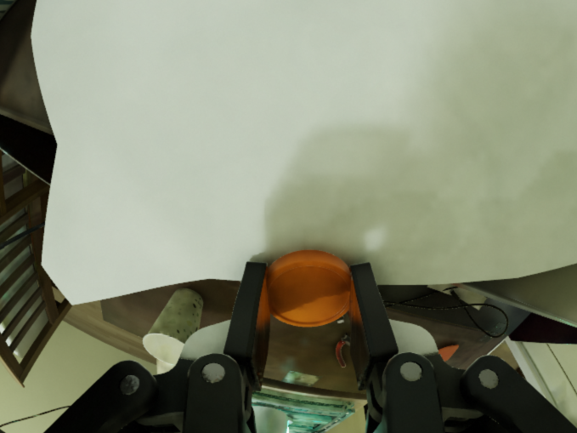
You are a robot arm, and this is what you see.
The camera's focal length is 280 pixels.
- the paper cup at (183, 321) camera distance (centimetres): 38
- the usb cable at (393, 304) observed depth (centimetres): 42
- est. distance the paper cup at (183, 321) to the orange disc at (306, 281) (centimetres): 37
